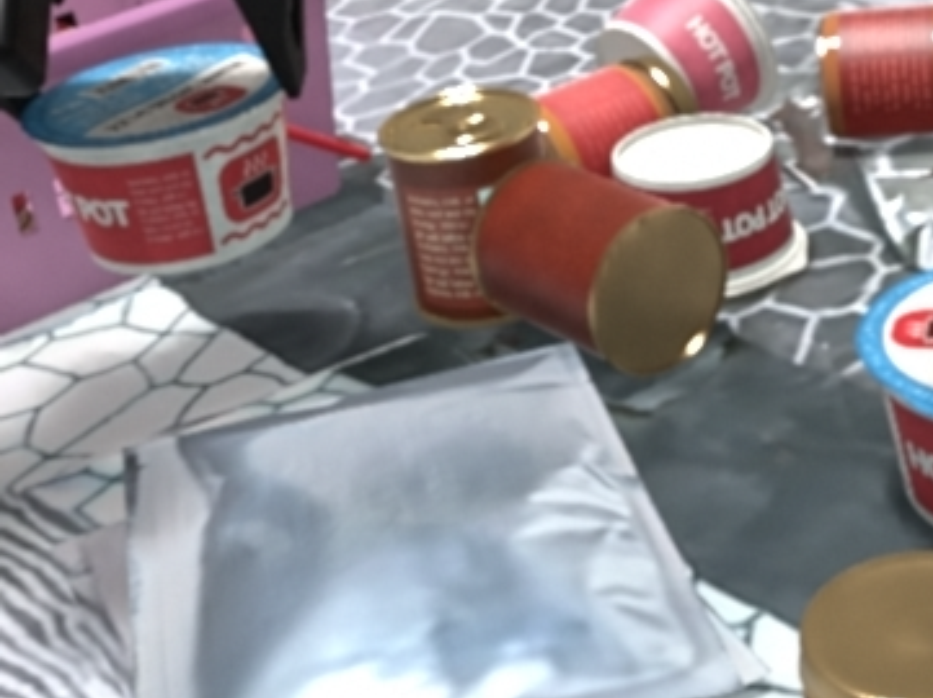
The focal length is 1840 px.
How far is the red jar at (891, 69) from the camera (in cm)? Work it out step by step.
Physical size ≈ 4.8 cm
Endpoints: (887, 8), (896, 136)
Apparent size = √((896 - 887)² + (136 - 8)²) = 128 px
Depth = focal length · physical size / apparent size = 1840 · 4.8 / 128 = 69.0 cm
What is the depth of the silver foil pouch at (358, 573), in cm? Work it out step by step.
Physical size ≈ 13.0 cm
Endpoints: (132, 618), (658, 515)
Apparent size = √((658 - 132)² + (618 - 515)²) = 536 px
Depth = focal length · physical size / apparent size = 1840 · 13.0 / 536 = 44.6 cm
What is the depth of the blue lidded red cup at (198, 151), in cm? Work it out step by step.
Physical size ≈ 6.8 cm
Endpoints: (65, 196), (286, 122)
Apparent size = √((286 - 65)² + (196 - 122)²) = 233 px
Depth = focal length · physical size / apparent size = 1840 · 6.8 / 233 = 53.7 cm
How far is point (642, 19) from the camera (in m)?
0.697
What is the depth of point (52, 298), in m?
0.658
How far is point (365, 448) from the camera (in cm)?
48.3
